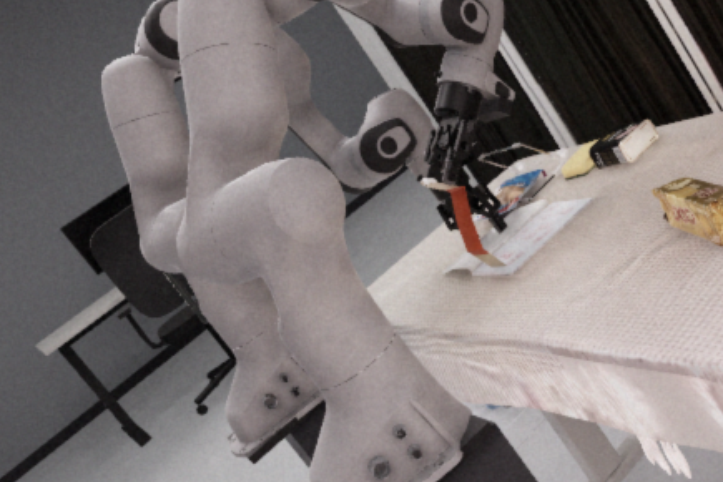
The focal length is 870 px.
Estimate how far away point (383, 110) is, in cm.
157.5
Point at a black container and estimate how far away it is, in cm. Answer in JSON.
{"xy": [630, 138], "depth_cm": 155.7}
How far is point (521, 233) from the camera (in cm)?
156.7
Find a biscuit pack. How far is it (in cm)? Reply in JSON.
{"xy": [703, 213], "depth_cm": 107.3}
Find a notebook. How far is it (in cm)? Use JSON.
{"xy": [539, 230], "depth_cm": 152.2}
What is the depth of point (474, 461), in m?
1.002
